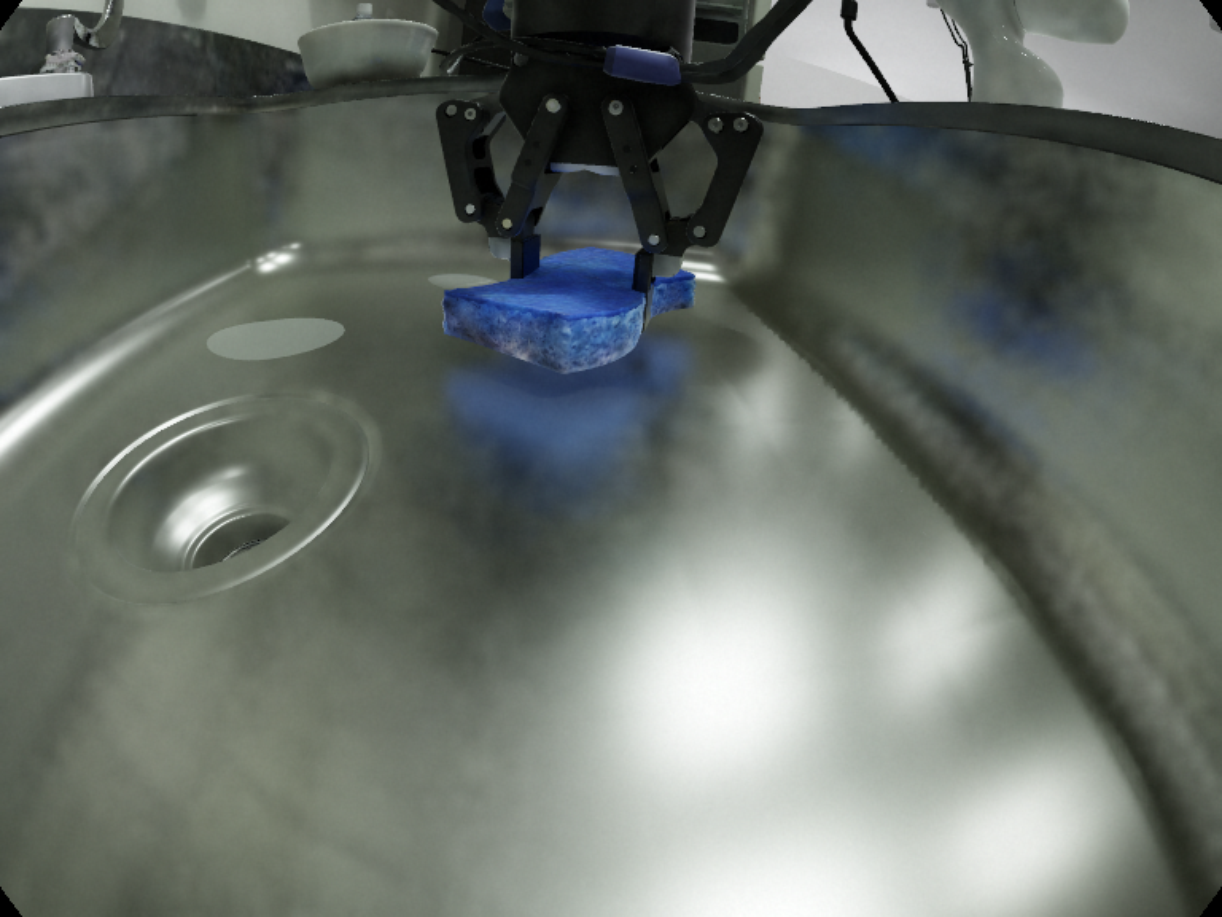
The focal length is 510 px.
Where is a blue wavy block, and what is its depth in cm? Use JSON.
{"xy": [599, 311], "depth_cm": 18.1}
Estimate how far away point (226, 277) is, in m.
0.265
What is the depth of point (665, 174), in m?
0.333
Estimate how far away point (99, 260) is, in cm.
14.8
